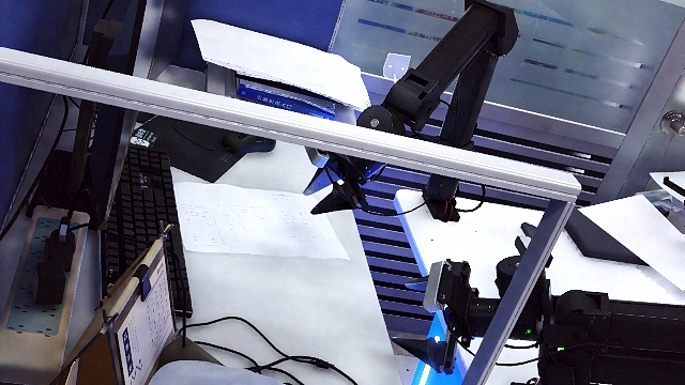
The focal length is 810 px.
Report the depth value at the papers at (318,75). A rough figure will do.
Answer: 6ft
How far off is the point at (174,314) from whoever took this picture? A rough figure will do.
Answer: 4ft
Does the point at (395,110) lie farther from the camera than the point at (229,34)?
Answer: Nope
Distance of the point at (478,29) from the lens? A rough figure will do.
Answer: 5ft
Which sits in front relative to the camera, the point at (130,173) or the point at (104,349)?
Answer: The point at (104,349)
